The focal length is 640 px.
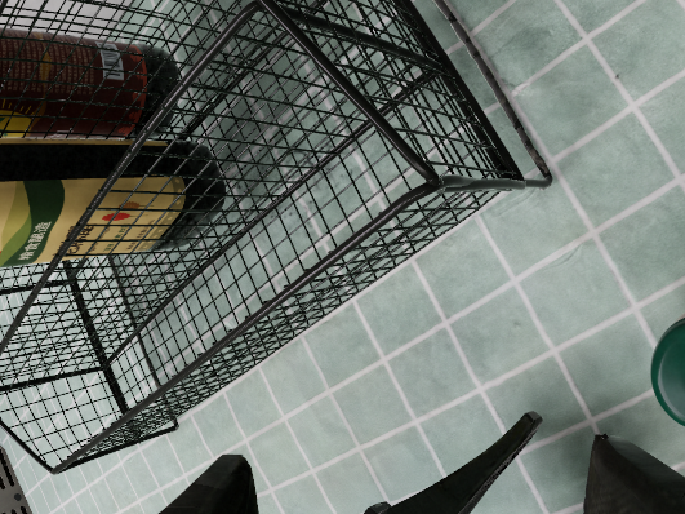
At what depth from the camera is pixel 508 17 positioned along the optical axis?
29.2 cm

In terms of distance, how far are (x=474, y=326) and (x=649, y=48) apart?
0.533ft

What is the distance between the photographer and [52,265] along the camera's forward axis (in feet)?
0.92

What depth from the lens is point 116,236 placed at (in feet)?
1.08

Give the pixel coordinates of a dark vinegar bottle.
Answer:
(0, 186)

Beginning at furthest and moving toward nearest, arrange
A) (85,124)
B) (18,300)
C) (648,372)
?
1. (18,300)
2. (85,124)
3. (648,372)

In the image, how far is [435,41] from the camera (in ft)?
0.89

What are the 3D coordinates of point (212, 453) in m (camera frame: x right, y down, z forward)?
(-0.102, 0.149, 0.465)

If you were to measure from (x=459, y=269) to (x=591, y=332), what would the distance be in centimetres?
7.6

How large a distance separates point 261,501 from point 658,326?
0.997 ft

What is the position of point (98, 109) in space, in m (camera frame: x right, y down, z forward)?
(-0.140, -0.085, 0.342)

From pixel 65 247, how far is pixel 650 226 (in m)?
0.26

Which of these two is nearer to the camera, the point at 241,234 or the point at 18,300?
the point at 241,234

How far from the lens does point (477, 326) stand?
319 millimetres

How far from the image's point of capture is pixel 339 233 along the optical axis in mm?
369

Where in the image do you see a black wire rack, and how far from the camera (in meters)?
(441, 62), 0.267 meters

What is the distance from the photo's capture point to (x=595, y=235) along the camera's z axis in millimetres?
275

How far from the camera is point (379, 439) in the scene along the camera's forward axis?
365mm

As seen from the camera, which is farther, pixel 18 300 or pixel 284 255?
pixel 18 300
